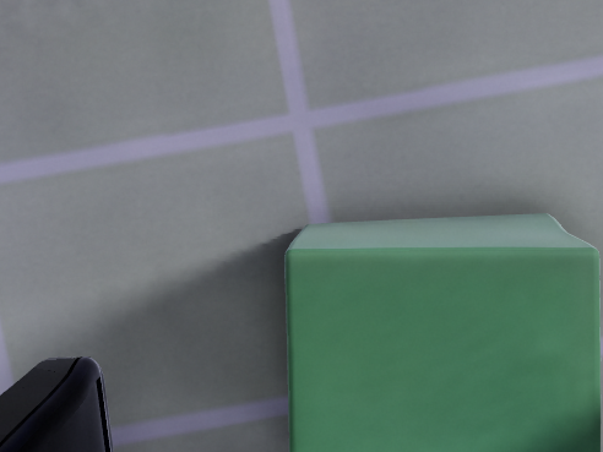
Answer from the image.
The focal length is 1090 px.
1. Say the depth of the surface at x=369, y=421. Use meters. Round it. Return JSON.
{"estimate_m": 0.12}
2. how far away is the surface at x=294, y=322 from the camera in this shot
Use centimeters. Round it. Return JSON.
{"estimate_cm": 12}
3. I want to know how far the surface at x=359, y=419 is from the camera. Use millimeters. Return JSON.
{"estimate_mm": 119}
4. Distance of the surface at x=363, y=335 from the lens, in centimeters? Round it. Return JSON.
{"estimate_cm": 12}
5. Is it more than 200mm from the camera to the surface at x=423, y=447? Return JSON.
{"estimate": false}
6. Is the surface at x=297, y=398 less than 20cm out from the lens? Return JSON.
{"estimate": true}
